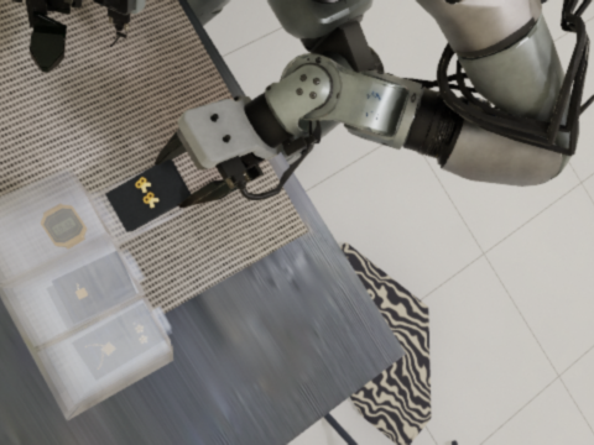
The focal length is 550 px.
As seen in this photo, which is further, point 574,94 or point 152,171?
point 152,171

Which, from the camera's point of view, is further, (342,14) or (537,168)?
(342,14)

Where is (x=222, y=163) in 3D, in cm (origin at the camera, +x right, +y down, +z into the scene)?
(-6.2, -4.9, 45.6)

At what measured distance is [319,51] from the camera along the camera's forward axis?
74.2 cm

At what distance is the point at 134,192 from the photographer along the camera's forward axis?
1.840 ft

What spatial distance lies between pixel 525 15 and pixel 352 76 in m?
0.146

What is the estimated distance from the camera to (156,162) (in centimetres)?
55.7

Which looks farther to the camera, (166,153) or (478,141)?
(166,153)

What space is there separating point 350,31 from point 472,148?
13.03 inches

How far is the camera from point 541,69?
0.387 m

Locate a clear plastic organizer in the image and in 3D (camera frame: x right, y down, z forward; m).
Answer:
[88,324], at (-0.170, 0.083, 0.457)

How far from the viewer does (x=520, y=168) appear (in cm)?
45.0

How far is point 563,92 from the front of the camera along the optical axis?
1.267 feet

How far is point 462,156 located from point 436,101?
0.167 ft

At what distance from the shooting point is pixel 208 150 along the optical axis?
0.444 meters

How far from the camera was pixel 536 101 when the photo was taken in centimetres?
40.7

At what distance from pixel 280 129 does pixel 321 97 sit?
4.9cm

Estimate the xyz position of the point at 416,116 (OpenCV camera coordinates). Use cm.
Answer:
(10.0, -8.9, 45.6)
